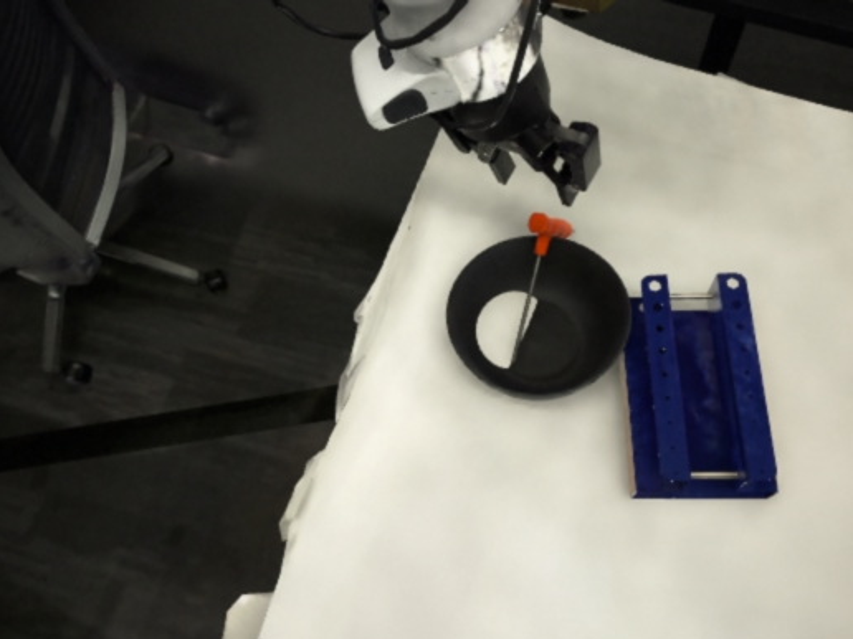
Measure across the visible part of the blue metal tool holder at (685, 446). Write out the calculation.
Physical size ≈ 12.4 cm
Opposite edges: (621, 393), (763, 382)
Size in pixels = √((763 - 621)² + (393 - 382)²) = 142 px
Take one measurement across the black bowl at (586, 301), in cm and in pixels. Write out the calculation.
Physical size ≈ 16.8 cm
Opposite edges: (477, 255), (599, 377)
Size in pixels = √((599 - 477)² + (377 - 255)²) = 173 px
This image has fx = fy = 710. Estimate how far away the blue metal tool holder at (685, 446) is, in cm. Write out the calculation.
Depth = focal length × physical size / size in pixels = 710 × 12.4 / 142 = 62.0 cm
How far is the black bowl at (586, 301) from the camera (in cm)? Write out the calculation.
Depth = focal length × physical size / size in pixels = 710 × 16.8 / 173 = 68.9 cm
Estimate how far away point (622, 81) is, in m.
0.826
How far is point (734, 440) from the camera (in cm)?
60.3
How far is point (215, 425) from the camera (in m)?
1.653
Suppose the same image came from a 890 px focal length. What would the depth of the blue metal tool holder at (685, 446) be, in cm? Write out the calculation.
Depth = focal length × physical size / size in pixels = 890 × 12.4 / 142 = 77.7 cm
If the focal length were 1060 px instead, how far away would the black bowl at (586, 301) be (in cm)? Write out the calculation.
Depth = focal length × physical size / size in pixels = 1060 × 16.8 / 173 = 102.9 cm
